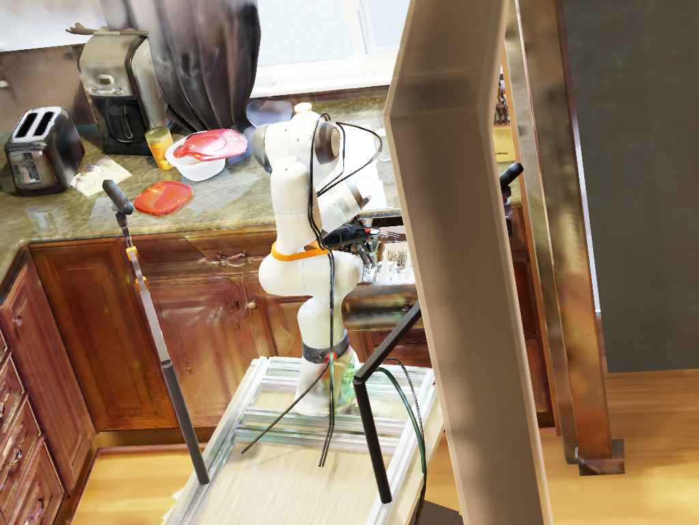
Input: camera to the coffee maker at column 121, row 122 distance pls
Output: About 4.99 m
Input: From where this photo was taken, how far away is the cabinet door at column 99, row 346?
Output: About 5.04 m
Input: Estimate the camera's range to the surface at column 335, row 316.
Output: About 4.01 m
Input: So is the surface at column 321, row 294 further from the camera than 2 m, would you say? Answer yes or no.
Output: Yes
